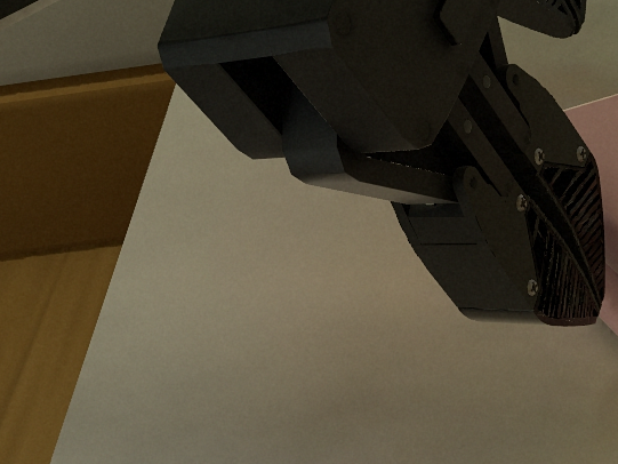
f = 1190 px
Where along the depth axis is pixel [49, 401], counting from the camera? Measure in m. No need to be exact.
1.7
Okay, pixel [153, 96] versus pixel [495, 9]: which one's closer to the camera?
pixel [495, 9]
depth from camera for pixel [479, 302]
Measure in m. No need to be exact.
0.3
